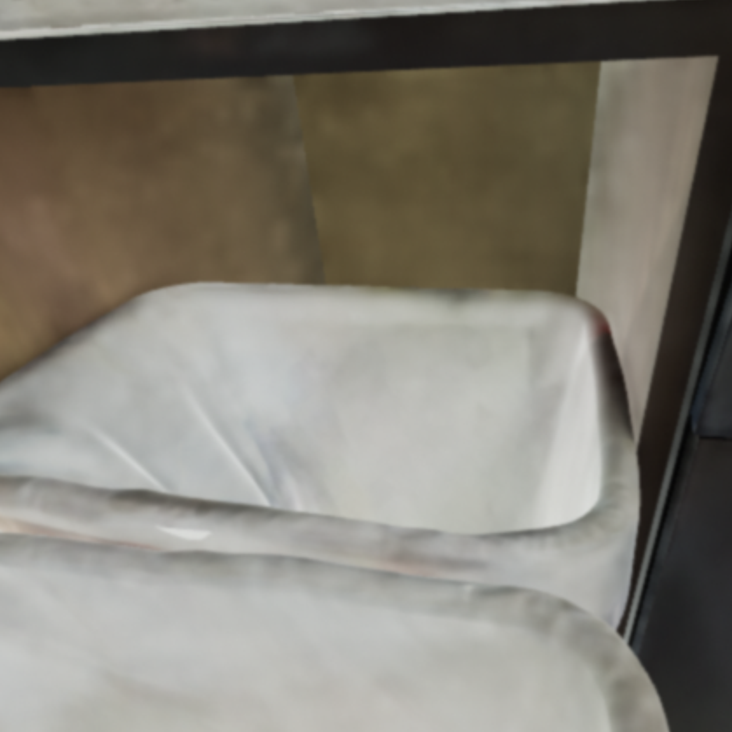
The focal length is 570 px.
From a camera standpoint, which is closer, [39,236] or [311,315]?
[39,236]

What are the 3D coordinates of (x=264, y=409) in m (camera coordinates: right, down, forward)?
(-0.089, 0.042, 0.522)

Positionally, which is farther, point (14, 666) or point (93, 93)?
point (93, 93)

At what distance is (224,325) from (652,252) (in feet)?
1.164

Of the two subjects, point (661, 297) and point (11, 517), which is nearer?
point (661, 297)

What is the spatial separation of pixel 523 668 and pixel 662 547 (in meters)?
0.131

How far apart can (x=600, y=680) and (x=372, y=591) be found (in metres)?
0.084

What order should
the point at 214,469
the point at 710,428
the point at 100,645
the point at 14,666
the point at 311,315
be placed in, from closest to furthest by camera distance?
1. the point at 710,428
2. the point at 100,645
3. the point at 14,666
4. the point at 214,469
5. the point at 311,315

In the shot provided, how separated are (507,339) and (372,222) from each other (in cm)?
45.7

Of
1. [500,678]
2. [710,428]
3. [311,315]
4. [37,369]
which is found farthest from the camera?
[311,315]

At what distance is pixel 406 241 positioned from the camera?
2.781 ft

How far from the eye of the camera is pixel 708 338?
0.754 feet

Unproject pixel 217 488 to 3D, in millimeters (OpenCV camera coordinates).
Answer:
(-112, 96, 443)

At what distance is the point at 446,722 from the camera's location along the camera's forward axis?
0.219m

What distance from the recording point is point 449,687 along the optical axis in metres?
0.208

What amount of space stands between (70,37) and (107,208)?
24.0cm

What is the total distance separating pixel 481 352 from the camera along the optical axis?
451mm

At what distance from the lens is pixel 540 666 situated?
0.186m

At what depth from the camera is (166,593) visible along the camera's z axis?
0.231 m

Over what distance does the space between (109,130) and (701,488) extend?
47.8cm

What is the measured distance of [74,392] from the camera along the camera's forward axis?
1.331 ft

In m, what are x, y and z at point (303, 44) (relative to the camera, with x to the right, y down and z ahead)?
(-0.021, -0.115, 0.226)

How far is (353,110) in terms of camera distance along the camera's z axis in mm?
786
